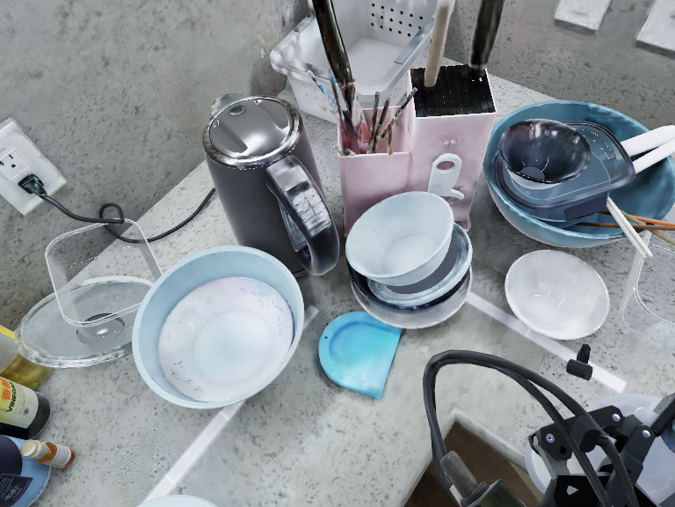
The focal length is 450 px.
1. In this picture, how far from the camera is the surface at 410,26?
931 millimetres
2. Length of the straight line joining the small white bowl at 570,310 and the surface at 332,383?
346 millimetres
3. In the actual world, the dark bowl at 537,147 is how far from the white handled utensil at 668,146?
174 millimetres
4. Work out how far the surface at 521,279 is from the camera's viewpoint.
639 millimetres
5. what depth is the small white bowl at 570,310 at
626 millimetres
